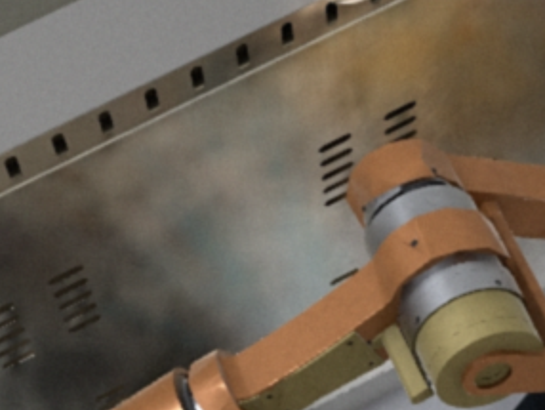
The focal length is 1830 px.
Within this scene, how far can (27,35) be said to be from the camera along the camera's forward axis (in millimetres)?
1066

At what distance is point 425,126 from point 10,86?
1.060ft

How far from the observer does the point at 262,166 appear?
1.183 m

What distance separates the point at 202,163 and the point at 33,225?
115mm

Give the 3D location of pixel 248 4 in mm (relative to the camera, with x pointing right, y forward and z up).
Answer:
(-14, 1066, 116)

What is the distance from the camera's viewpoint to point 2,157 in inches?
40.63

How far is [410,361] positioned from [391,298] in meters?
0.034

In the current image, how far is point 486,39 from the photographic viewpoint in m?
1.197

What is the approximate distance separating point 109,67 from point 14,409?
1.072ft

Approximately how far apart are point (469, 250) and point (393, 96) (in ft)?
0.929

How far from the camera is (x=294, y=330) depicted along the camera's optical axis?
0.969 m

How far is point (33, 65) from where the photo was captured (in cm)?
105.6

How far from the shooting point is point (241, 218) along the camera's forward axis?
122.2 centimetres

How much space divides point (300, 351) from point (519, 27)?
1.134ft

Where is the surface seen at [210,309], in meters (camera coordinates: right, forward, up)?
(-0.044, 1.303, -0.075)

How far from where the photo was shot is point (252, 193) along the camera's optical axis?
3.950 feet

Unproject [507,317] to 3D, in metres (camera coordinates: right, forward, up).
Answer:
(0.117, 0.905, -0.056)

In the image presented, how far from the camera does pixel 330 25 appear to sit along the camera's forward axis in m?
1.092
